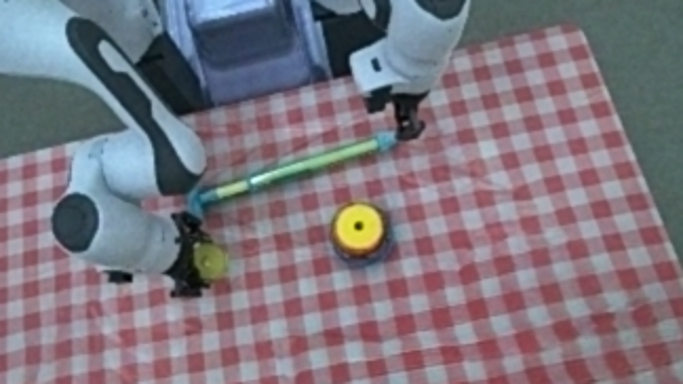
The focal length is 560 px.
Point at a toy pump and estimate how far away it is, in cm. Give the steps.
Location: (194, 205)
Edges: (190, 205), (383, 133)
Size in the image = √((383 - 190)² + (205 - 133)²) = 206 px
Real size ≈ 39.3 cm
Distance from the camera = focal length · real size / size in the image = 560 · 39.3 / 206 = 106.8 cm
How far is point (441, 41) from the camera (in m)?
0.677
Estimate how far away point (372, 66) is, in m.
0.776
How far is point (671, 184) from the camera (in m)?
1.690
